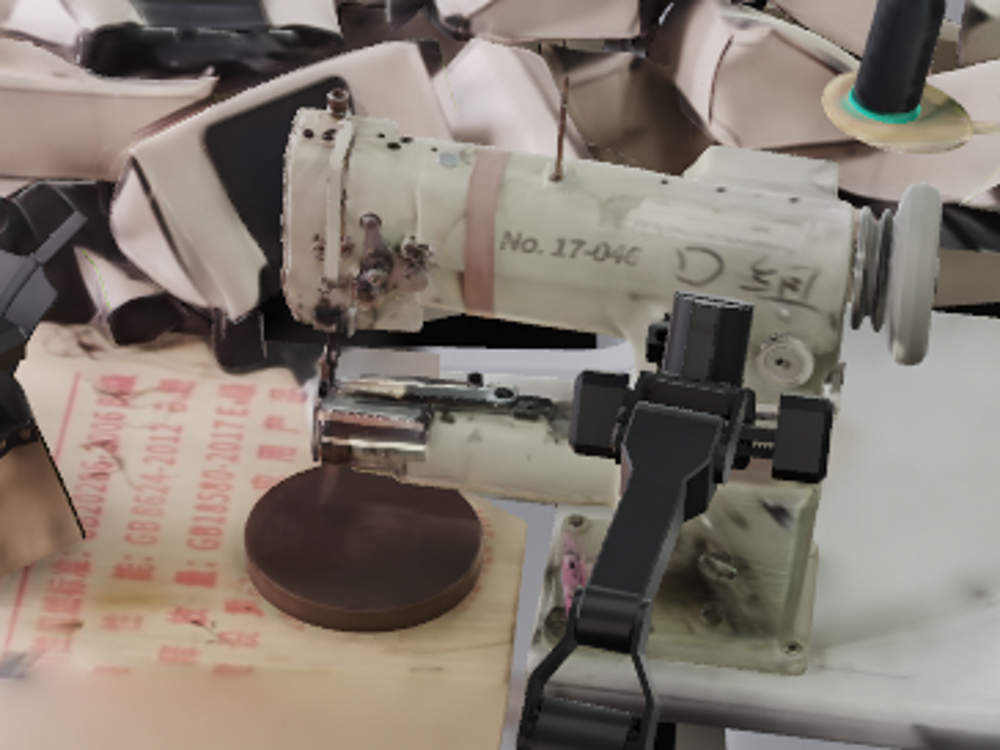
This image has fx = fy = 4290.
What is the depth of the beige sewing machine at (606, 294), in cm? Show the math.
True size ≈ 43.0 cm
Opposite edges: (283, 258), (843, 322)
Apparent size = √((843 − 283)² + (322 − 258)²) = 564 px
Distance = focal length × true size ÷ apparent size = 4290 × 43.0 ÷ 564 = 327.1 cm
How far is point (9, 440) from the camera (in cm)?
337.7
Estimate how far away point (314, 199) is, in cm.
326.0
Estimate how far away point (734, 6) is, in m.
3.884
